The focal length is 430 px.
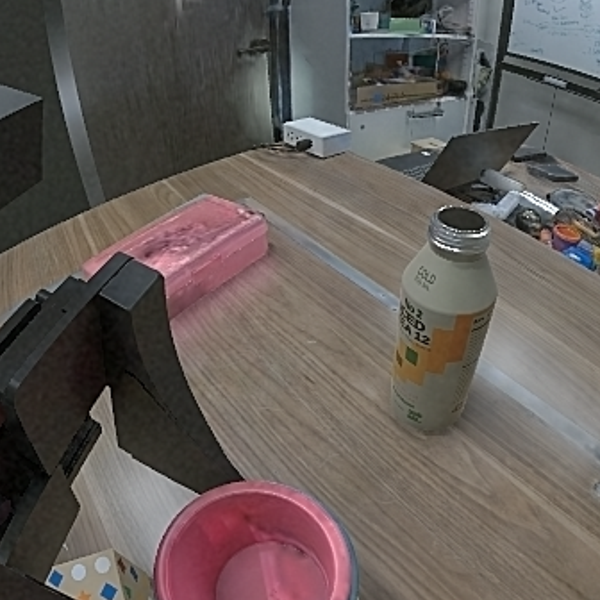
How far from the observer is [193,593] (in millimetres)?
139

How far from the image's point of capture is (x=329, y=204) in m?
0.66

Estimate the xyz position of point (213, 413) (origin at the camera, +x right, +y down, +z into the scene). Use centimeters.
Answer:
(-7.9, 9.9, 37.2)

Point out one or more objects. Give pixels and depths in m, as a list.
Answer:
- pink stacking cup (270, 575): 0.162 m

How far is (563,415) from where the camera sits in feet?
1.08

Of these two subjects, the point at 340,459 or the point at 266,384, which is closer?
the point at 340,459

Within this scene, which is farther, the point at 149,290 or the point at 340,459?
the point at 340,459

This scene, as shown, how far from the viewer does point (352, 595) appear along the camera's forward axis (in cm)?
12.0

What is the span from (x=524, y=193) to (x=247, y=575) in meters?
0.90

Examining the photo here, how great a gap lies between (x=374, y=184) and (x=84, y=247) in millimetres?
480

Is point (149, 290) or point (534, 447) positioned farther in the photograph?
point (534, 447)

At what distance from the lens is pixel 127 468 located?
333mm

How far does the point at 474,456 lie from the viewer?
31.2cm

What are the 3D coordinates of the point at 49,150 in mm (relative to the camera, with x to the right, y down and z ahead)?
(-1059, -631, 1546)

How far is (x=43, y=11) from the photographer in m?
1.23

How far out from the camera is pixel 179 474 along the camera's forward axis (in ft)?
0.56

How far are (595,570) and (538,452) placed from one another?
113mm

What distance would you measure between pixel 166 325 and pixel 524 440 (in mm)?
311
